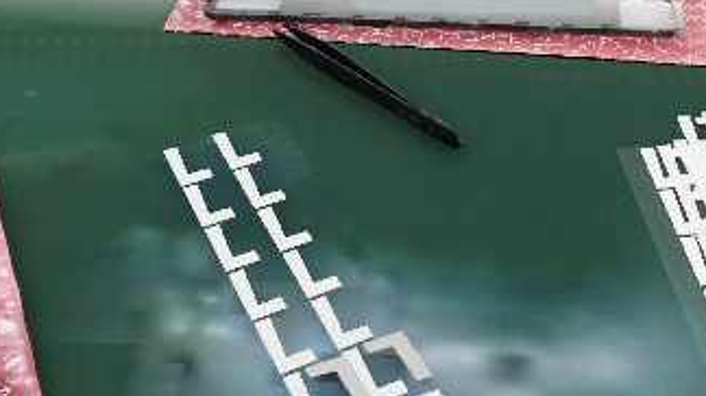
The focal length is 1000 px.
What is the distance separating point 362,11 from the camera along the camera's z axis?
0.521m

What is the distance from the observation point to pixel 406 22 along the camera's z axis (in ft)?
1.677

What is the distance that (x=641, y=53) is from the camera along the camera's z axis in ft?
1.625

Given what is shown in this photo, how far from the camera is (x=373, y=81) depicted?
0.464 metres

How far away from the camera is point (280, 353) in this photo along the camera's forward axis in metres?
0.359
